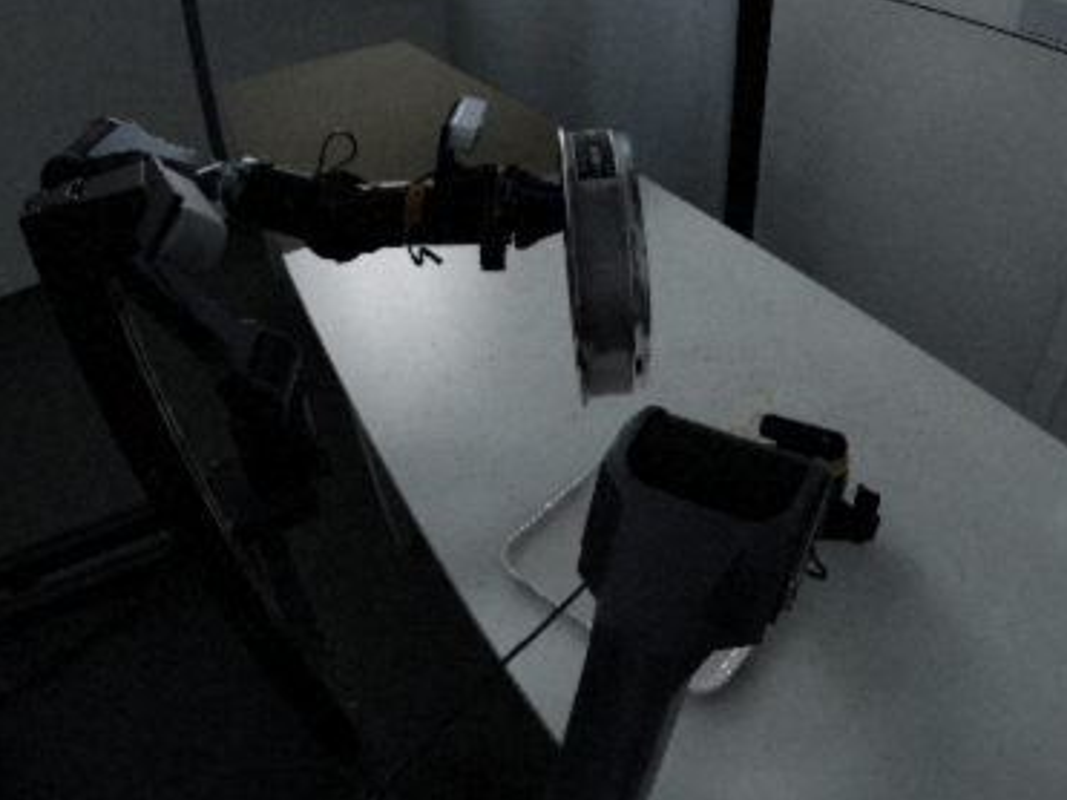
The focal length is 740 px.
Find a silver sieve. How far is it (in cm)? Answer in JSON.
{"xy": [596, 208], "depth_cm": 46.3}
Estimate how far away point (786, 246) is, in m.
1.779
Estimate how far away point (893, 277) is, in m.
1.533
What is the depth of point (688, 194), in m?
2.032
